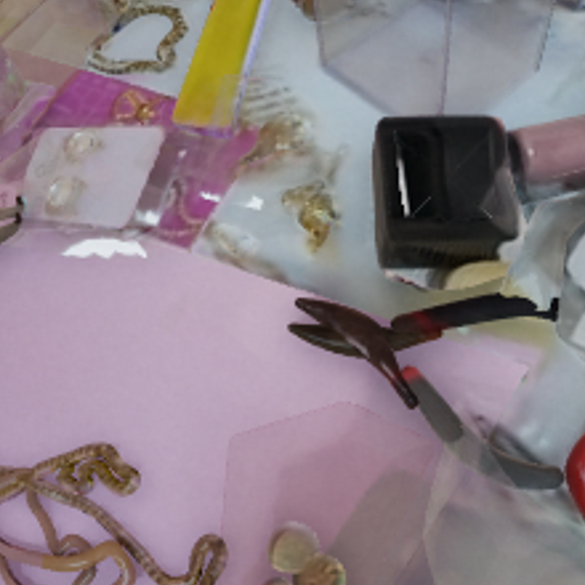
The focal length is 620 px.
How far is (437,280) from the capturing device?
22.5 centimetres

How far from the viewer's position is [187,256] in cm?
25.0

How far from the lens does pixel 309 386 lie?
223 millimetres

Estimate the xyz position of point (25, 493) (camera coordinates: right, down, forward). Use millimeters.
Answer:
(-104, 78, 219)

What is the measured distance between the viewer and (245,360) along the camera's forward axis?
23.0 centimetres

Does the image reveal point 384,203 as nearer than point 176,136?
Yes

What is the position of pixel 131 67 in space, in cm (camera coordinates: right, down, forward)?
(-8.4, -11.2, 29.7)

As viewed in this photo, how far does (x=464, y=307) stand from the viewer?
21.8cm

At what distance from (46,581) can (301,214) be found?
17.5cm

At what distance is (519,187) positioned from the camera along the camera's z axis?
0.744 ft

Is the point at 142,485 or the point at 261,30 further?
the point at 261,30

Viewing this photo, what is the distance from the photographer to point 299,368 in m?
0.23

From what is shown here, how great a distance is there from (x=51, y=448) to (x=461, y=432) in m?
0.15

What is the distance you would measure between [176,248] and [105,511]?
4.23 inches

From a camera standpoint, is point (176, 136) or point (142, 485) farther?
point (176, 136)

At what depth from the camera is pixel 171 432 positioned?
0.730 ft

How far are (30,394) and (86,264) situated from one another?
59 mm
